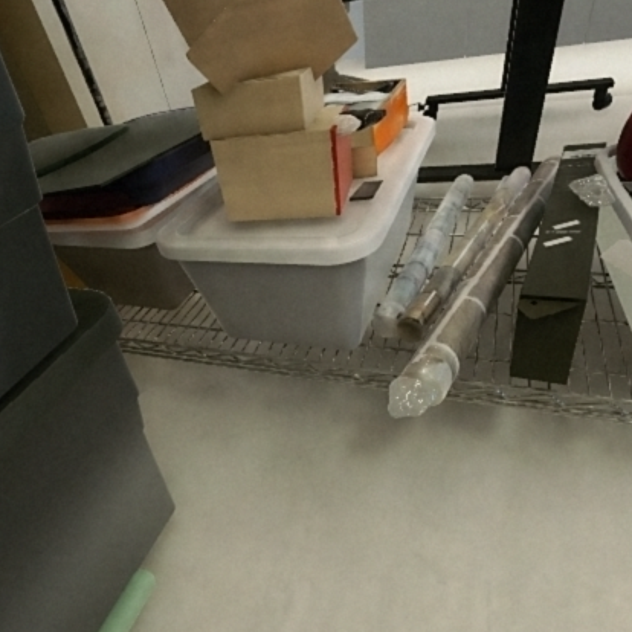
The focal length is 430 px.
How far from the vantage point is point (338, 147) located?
0.50m

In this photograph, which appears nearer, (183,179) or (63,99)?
(183,179)

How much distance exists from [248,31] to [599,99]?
1.68m

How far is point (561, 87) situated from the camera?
1.66 meters

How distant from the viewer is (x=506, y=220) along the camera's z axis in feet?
2.34

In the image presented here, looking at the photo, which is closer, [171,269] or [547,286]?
[547,286]

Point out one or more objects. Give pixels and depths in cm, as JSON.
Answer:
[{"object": "roll", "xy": [513, 232], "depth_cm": 67.0}, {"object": "tan box", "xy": [249, 29], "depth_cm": 44.0}]

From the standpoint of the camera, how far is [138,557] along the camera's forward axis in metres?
0.48

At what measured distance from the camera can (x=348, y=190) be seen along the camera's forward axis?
0.59 m

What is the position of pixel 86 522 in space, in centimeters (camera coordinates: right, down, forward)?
(-23.5, 21.3, 39.5)

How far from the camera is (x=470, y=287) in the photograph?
1.863ft

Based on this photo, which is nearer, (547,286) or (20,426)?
(20,426)

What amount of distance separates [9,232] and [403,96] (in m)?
0.62

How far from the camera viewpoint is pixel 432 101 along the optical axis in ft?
5.90

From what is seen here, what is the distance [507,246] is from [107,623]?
70.4cm

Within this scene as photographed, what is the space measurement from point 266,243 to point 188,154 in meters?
0.17

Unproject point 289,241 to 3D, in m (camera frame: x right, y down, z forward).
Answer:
(-0.033, -0.073, 0.479)

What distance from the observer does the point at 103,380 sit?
38.4cm
